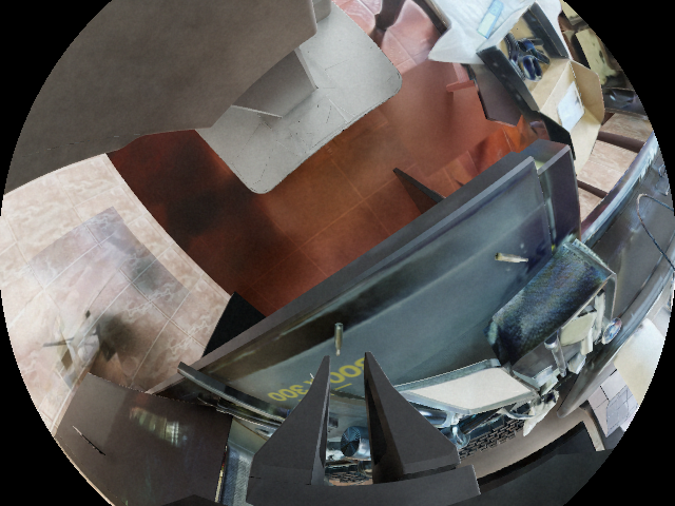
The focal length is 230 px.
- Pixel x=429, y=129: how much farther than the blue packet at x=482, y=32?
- 19.3 inches
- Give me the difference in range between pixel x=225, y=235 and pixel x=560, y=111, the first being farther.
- 26.5 inches
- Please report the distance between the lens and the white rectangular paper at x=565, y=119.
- 10.6 inches
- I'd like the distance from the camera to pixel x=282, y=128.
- 20.2 inches
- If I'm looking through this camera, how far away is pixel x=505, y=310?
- 4.8 inches
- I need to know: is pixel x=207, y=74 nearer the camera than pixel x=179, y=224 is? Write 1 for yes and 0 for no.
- 1
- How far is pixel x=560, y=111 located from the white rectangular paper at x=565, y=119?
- 1.4 inches
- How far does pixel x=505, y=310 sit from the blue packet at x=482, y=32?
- 19.4 inches
